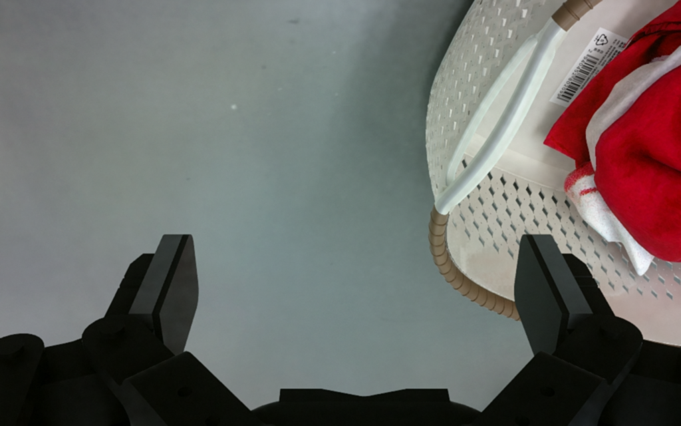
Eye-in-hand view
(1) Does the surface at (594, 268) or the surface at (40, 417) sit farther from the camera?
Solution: surface at (594, 268)
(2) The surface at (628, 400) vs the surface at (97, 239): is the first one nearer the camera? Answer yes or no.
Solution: Yes
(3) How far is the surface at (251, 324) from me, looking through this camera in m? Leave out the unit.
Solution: 0.648
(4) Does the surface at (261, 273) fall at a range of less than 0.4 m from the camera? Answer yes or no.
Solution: No
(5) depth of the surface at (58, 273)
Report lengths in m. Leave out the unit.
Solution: 0.592
